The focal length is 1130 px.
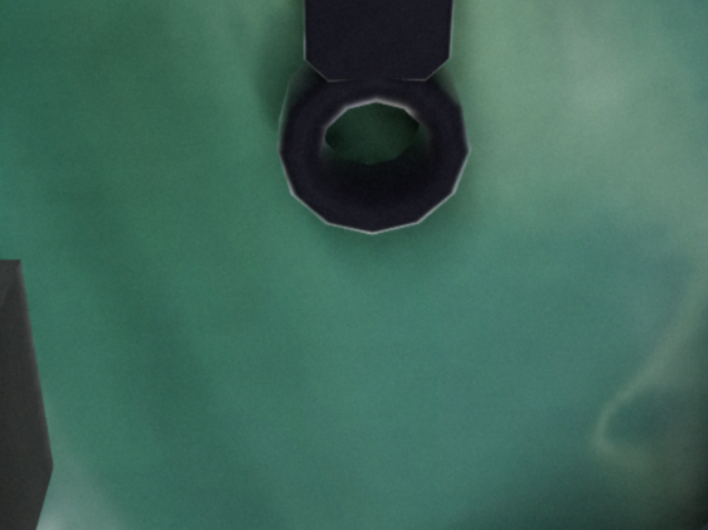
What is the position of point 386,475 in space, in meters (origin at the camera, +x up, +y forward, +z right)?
(-0.036, 0.195, 0.005)

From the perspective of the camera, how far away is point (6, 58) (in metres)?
0.152

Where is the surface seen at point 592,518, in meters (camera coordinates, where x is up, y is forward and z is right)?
(-0.045, 0.202, 0.042)

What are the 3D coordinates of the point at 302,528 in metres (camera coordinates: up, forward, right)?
(-0.047, 0.201, -0.009)

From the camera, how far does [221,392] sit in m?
0.184

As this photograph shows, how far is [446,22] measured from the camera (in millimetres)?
135

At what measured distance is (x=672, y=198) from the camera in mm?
168

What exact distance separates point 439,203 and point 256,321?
0.137 ft

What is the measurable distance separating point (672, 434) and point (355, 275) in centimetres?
6.3

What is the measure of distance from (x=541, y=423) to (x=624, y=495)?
0.023 m

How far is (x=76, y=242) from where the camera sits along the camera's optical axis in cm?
16.8

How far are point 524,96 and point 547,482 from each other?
0.073m

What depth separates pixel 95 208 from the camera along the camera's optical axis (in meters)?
0.165

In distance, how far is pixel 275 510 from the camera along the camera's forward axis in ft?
0.650

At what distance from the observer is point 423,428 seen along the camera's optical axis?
7.46 inches

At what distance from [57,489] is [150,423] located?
0.074 feet

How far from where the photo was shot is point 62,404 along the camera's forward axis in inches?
7.24

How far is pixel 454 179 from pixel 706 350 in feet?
0.201
